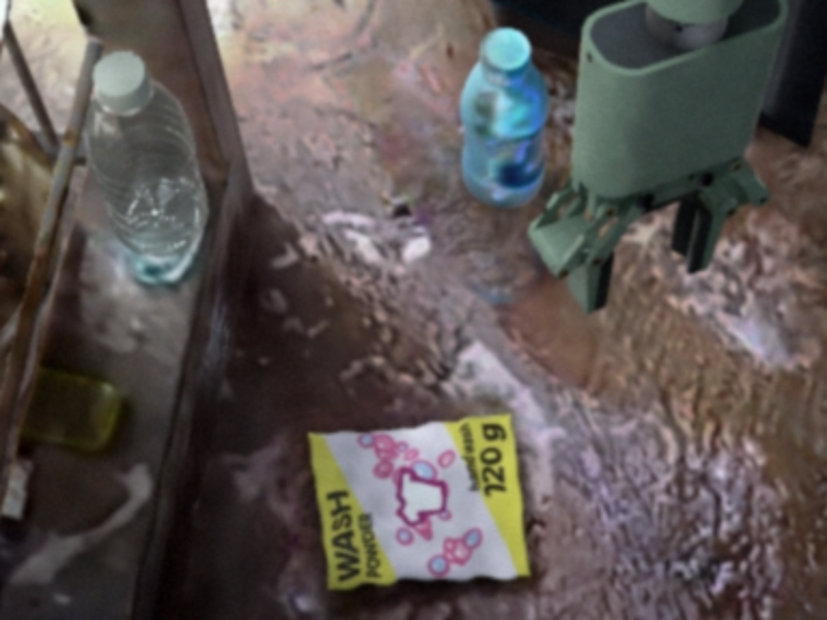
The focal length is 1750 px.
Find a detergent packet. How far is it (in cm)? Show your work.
Position in the image: (457, 485)
Opposite edges: (321, 514), (521, 495)
Size in the image = sqrt((521 - 321)^2 + (514 - 495)^2) = 201 px
Physical size ≈ 12.7 cm
Depth = focal length * physical size / size in the image = 1750 * 12.7 / 201 = 110.6 cm
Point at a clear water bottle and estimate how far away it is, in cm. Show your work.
Position in the image: (121, 160)
Opposite edges: (96, 181), (195, 159)
Size in the image = sqrt((195 - 96)^2 + (181 - 159)^2) = 101 px
Physical size ≈ 5.8 cm
Depth = focal length * physical size / size in the image = 1750 * 5.8 / 101 = 100.5 cm
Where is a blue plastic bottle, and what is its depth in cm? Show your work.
Position in the image: (489, 121)
Opposite edges: (465, 135), (544, 135)
Size in the image = 544 - 465 = 79 px
Physical size ≈ 5.2 cm
Depth = focal length * physical size / size in the image = 1750 * 5.2 / 79 = 115.2 cm
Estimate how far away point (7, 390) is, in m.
0.907
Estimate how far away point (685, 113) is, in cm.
82.8
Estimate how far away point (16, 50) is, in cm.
107.6
